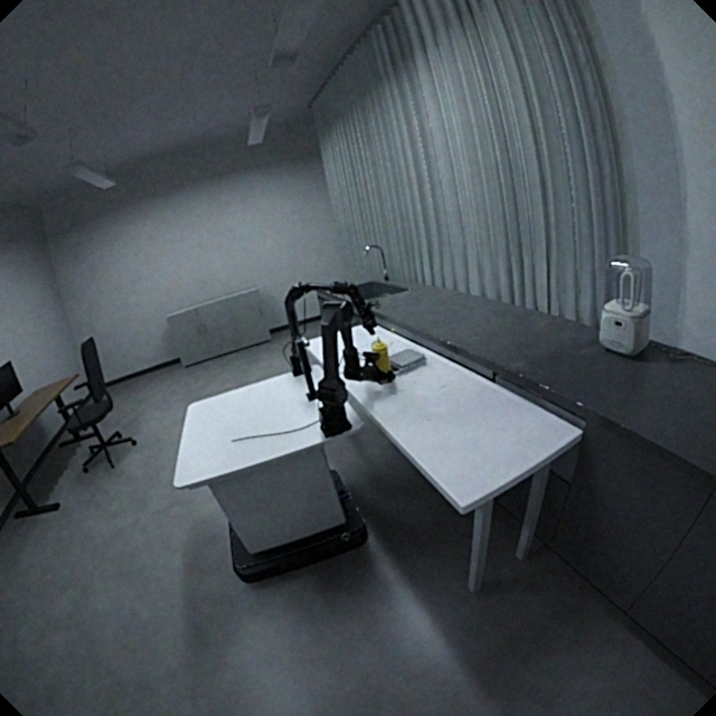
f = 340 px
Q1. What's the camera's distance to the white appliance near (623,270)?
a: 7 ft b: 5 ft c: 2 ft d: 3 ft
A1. d

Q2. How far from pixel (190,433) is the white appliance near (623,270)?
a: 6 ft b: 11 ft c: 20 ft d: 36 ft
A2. a

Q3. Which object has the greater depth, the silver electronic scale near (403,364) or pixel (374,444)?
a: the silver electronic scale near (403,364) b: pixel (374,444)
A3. b

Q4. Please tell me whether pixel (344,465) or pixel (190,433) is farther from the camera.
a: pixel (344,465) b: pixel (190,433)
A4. a

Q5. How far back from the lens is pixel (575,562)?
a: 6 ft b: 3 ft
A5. b

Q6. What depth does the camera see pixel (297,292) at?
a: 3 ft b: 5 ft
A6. b

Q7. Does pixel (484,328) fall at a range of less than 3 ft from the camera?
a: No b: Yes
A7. a

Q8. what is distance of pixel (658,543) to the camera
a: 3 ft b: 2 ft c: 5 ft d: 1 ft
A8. b

